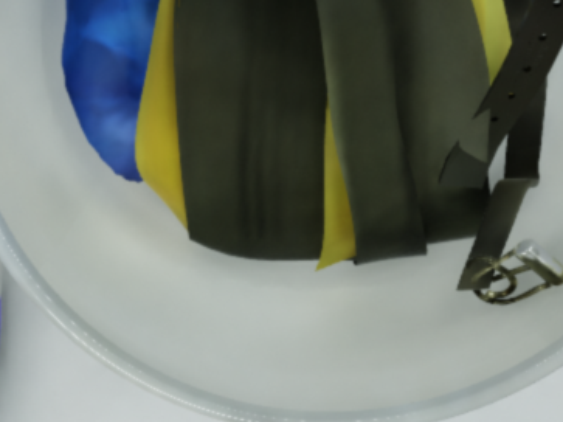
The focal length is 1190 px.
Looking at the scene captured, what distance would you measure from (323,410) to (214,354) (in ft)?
0.065

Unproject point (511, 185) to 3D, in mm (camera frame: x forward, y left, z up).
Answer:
(201, -38, 4)

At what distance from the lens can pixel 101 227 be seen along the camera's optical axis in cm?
20.3

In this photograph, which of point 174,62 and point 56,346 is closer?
point 174,62

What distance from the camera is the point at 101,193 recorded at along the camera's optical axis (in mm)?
213

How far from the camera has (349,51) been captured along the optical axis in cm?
18.1

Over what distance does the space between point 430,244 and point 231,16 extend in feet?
0.197

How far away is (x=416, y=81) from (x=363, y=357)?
4.5 centimetres

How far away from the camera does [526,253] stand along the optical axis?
0.602ft

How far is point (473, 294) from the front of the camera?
0.668ft

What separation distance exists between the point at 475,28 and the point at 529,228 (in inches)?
1.62

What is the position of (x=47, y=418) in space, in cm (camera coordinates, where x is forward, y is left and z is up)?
(26.0, 5.1, -4.5)

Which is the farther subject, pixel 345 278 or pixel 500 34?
pixel 345 278

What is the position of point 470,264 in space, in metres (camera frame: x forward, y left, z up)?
(0.189, -0.030, -0.008)

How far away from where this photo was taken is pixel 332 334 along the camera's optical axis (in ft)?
0.669

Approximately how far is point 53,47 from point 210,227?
44 mm

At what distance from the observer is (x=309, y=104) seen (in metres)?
0.197

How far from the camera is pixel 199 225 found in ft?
0.674

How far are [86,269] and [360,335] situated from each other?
0.158ft

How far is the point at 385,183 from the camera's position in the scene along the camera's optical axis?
0.196m

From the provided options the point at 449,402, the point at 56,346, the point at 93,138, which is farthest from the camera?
the point at 56,346

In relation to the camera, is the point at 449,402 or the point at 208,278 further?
the point at 208,278

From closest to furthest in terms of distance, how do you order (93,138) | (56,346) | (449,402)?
(449,402) < (93,138) < (56,346)
